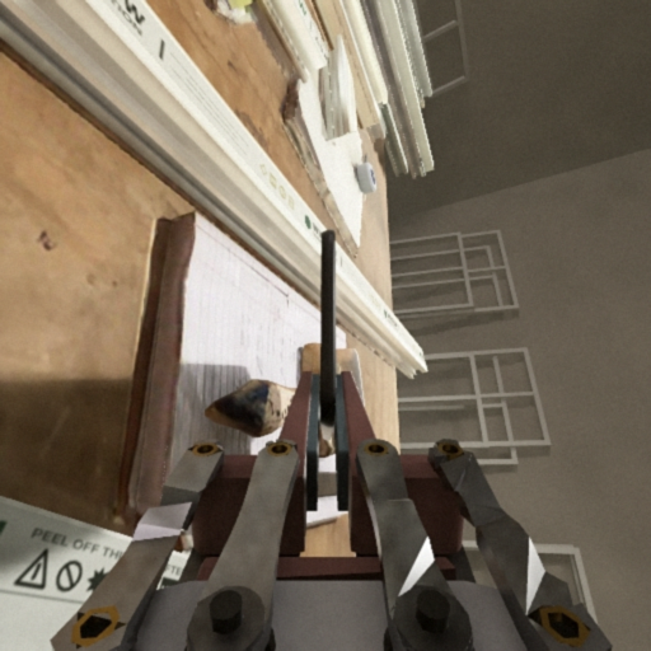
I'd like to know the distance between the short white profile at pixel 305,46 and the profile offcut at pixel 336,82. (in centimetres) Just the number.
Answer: 16.1
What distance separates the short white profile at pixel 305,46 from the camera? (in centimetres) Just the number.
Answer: 56.4
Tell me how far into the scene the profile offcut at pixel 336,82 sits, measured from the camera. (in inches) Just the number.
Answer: 28.1
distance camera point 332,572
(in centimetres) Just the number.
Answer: 7.0
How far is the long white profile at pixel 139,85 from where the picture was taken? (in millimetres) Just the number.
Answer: 246
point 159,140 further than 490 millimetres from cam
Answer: no
